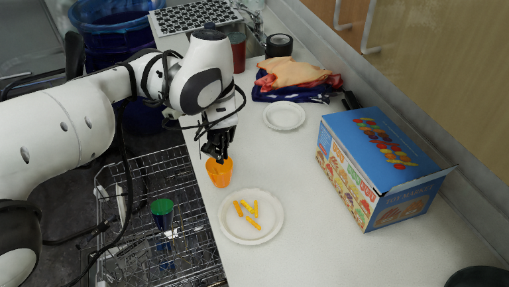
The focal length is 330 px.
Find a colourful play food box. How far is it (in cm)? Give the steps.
Pixel: (360, 163)
Edges: (318, 133), (427, 210)
Size in the image = √((427 - 318)² + (210 - 133)²) = 133 px
Actual size ≈ 34.3 cm
Distance = focal length × actual size / size in the image = 330 × 34.3 / 133 = 85.1 cm
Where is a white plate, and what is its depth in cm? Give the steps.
Pixel: (297, 115)
Edges: (261, 115), (306, 115)
Size in the image = 306 - 261 = 45 px
Actual size ≈ 15.3 cm
Distance = focal length × actual size / size in the image = 330 × 15.3 / 45 = 112.2 cm
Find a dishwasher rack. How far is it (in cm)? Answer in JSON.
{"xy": [130, 258], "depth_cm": 130.2}
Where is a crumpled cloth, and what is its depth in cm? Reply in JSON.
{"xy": [336, 77], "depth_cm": 125.3}
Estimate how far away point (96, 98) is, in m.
0.457
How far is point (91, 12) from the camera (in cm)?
214.7
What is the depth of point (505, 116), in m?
0.330
